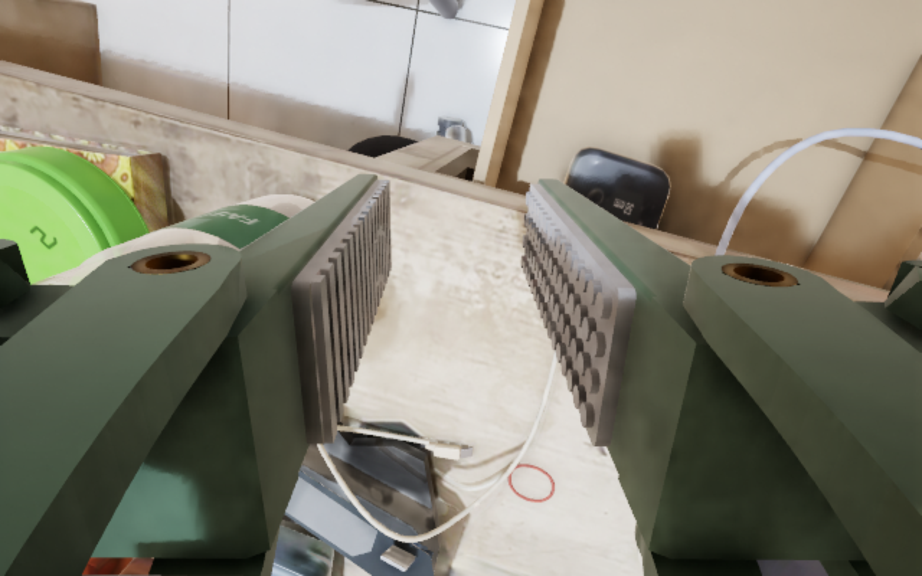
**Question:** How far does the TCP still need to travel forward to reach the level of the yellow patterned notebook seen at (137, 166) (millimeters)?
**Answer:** 173 millimeters more.

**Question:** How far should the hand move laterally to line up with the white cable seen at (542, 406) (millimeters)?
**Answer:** I'd say 54 millimeters to the right.

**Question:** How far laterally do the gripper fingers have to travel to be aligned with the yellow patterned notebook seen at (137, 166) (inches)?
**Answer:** Around 7.0 inches to the left.

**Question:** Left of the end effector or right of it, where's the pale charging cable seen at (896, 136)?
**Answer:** Looks like right.

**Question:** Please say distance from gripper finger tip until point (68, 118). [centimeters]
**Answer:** 31.2 centimeters from the fingertips.

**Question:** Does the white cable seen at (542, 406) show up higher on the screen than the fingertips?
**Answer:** No.

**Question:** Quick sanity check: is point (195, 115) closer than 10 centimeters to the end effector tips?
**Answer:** no

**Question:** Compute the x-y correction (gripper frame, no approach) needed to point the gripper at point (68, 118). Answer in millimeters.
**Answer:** You'd move 233 millimeters to the left and 14 millimeters up.

